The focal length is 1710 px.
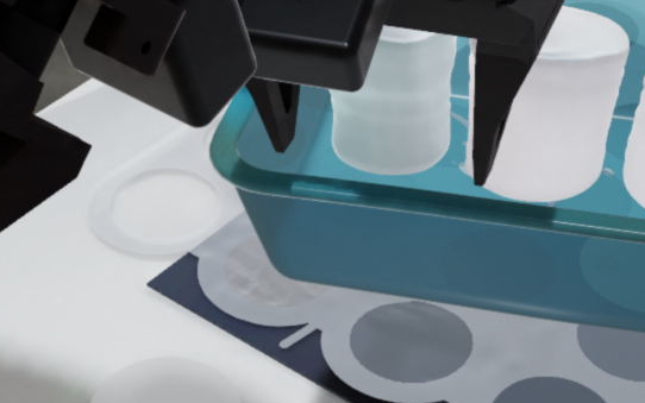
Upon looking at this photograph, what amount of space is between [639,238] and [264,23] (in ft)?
0.680

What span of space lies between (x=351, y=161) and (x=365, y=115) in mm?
25

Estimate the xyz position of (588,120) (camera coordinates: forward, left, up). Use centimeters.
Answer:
(78.6, -12.2, 3.7)

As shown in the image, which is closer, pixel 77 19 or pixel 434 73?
pixel 77 19

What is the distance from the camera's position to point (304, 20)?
0.510 m

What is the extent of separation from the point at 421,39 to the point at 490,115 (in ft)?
0.612

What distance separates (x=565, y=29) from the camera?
2.624 feet

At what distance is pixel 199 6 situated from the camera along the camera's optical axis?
355 mm

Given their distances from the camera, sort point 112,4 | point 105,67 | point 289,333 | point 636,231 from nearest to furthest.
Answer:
point 112,4
point 105,67
point 636,231
point 289,333

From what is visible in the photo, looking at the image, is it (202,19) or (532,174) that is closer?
(202,19)

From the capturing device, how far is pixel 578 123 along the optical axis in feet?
2.572

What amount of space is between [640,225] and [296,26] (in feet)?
0.667

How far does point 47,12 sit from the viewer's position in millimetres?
311

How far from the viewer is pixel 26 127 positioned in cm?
28.7

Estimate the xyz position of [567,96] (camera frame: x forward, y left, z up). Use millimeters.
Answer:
(777, -111, 48)

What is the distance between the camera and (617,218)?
2.155ft

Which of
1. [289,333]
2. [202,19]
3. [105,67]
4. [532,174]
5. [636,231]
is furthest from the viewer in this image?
[532,174]

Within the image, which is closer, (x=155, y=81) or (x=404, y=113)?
(x=155, y=81)

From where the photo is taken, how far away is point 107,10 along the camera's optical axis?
0.944ft

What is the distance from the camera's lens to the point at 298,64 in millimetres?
513

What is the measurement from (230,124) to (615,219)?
0.165m

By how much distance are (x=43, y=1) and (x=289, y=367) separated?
16.80 inches

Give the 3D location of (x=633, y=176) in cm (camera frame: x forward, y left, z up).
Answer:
(79.2, -14.4, 1.2)
